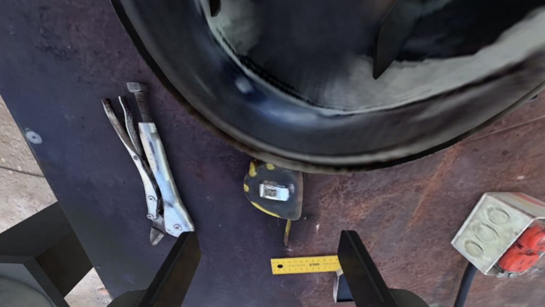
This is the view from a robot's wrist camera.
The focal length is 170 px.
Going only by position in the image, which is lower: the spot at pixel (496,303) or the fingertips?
the spot at pixel (496,303)
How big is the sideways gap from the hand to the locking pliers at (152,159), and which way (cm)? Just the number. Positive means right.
-13.4
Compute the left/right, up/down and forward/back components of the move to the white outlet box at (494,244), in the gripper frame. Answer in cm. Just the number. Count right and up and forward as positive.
(+29.1, -10.8, +7.7)
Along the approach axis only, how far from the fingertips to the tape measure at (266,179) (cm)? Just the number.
7.7
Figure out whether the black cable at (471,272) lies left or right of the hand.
right
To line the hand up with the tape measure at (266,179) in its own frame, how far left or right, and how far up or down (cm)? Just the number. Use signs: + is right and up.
(-0.4, -1.2)
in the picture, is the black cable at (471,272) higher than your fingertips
no
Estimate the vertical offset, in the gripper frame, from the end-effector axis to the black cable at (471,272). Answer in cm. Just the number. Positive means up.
-19.5
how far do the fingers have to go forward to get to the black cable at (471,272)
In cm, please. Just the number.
9.8
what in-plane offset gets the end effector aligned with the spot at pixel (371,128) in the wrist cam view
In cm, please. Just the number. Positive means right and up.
(+6.4, +5.8)
